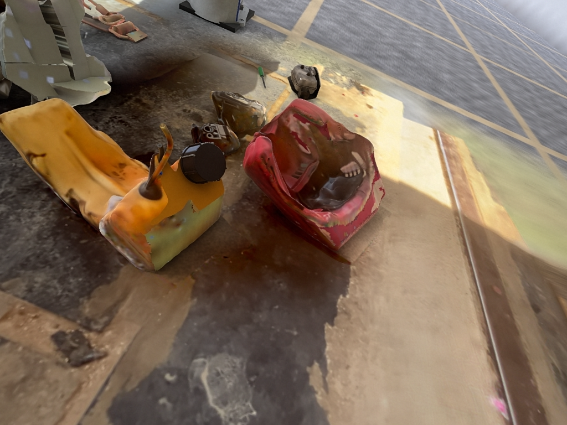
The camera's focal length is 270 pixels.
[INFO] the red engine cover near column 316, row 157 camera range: 0.488 m.
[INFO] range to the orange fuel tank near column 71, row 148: 0.328 m.
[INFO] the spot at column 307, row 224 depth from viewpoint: 0.396 m.
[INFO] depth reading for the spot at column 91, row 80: 0.449 m.
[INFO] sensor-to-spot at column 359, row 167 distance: 0.444 m.
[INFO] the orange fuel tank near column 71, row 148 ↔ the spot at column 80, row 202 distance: 0.068 m.
